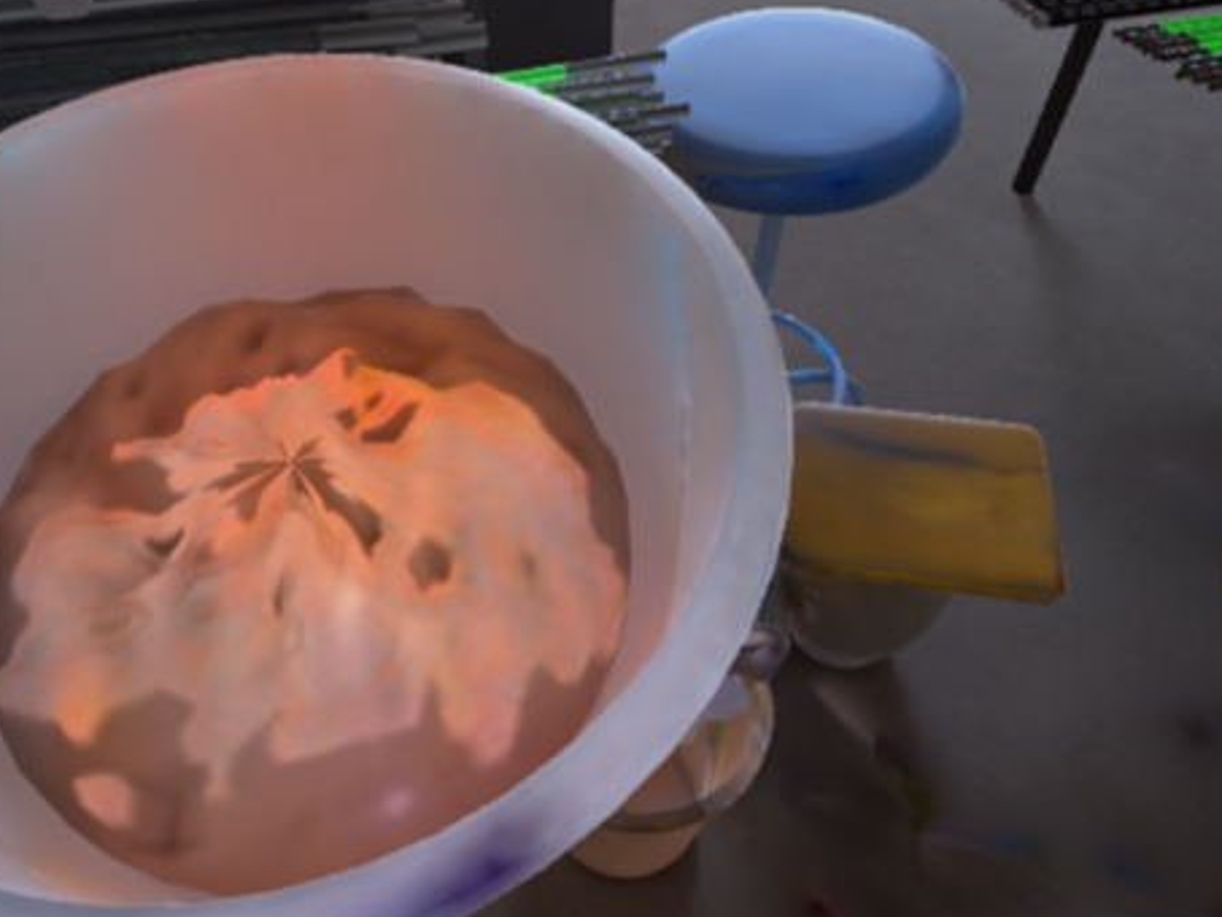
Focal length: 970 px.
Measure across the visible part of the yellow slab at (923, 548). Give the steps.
True size ≈ 25.5 cm
Opposite edges: (913, 644), (937, 415)
Apparent size = √((937 − 913)² + (644 − 415)²) = 230 px
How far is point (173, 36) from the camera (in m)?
0.52
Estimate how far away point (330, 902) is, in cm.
14.7
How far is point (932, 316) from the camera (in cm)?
158.8
